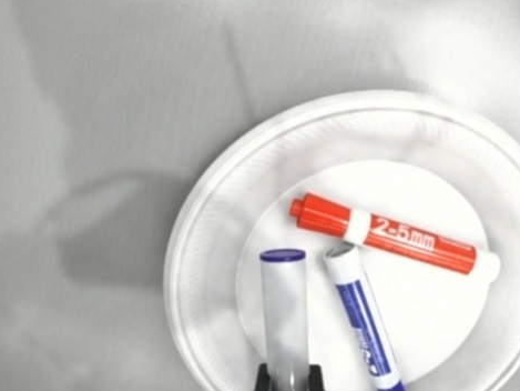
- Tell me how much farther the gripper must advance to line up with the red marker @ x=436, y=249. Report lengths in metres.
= 0.018
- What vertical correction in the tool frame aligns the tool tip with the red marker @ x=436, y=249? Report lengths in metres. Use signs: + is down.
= -0.061
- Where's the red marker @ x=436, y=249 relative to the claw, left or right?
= right
